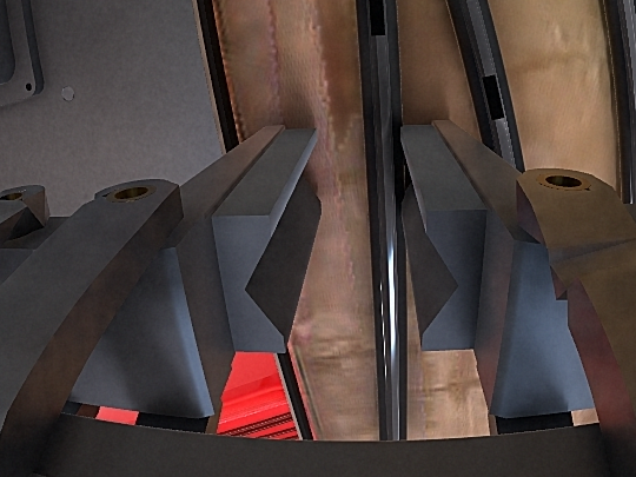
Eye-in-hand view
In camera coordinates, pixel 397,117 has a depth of ten centimetres.
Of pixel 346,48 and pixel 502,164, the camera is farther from pixel 346,48.
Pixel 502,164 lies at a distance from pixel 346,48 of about five centimetres.
